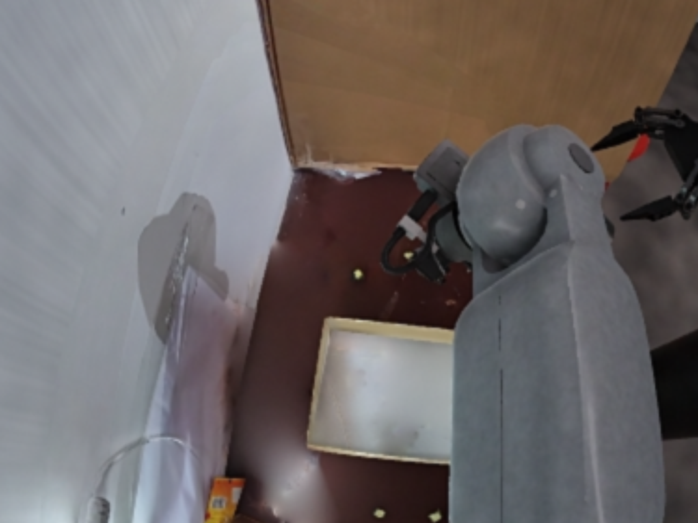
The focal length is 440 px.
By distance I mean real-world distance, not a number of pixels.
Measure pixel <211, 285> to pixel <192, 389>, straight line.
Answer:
About 113 millimetres.
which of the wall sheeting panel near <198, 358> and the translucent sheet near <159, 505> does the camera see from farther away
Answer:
The wall sheeting panel.
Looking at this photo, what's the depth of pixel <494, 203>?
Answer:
About 245 millimetres.
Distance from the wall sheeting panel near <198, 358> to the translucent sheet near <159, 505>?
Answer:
About 157 millimetres.
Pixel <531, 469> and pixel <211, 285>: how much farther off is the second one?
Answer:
About 312 millimetres.
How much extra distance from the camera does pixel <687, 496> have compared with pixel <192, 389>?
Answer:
About 567 millimetres.
